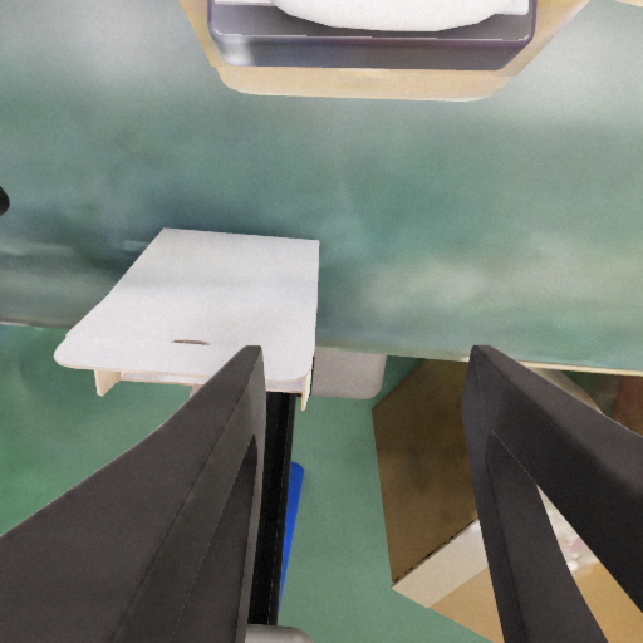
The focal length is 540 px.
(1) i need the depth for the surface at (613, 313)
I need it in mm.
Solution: about 388 mm
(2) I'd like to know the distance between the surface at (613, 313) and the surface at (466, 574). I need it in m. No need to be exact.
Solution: about 0.70 m
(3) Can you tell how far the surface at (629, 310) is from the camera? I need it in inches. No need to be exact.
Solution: about 15 in
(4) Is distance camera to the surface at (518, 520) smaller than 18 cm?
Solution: yes
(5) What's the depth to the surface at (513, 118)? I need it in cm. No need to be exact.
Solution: about 33 cm
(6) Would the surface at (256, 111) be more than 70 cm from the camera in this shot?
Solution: no
